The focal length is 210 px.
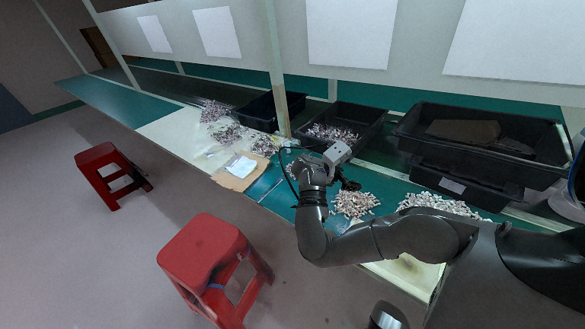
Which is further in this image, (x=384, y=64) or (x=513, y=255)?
(x=384, y=64)

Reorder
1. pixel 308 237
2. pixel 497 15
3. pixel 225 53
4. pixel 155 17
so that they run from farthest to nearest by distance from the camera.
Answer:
pixel 155 17 > pixel 225 53 > pixel 497 15 > pixel 308 237

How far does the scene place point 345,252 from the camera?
34.6cm

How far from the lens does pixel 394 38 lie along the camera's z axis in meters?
0.611

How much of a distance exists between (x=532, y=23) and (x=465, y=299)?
23.25 inches

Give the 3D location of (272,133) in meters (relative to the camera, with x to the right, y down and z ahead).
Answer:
(-0.117, -0.178, 1.203)

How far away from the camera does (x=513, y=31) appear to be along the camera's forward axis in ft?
1.538

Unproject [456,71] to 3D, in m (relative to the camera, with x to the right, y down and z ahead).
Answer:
(0.448, -0.252, 0.568)

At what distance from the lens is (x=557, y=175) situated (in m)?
0.547

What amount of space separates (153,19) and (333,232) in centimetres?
168.0

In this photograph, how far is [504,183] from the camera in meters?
0.749

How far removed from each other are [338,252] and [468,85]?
58.6 cm

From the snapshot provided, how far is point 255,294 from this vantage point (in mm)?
1116

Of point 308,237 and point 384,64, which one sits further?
point 384,64

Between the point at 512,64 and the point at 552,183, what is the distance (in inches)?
13.98

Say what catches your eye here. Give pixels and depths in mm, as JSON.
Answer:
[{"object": "black bin", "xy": [471, 140], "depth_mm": 742}, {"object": "red plastic stool", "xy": [258, 287], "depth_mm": 1140}]

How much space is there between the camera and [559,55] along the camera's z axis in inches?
17.70

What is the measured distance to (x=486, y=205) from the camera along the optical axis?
2.178 ft
